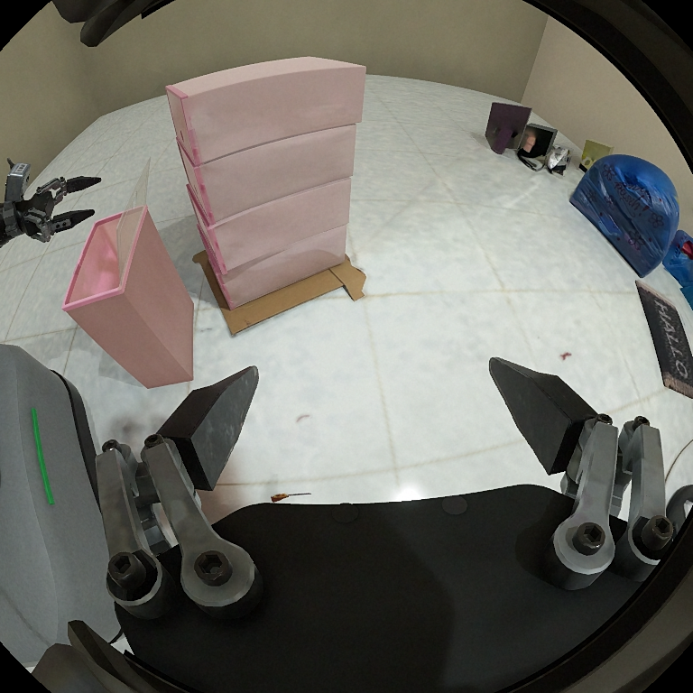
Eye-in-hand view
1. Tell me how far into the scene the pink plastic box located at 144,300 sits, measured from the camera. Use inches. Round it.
16 inches.
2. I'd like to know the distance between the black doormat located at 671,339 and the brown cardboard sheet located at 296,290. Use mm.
1386 millimeters.
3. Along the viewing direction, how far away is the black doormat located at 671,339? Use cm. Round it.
75 centimeters.
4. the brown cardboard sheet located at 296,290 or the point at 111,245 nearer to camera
The point at 111,245.
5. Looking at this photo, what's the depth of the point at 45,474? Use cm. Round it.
27 centimeters.
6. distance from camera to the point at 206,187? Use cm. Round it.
41 centimeters.
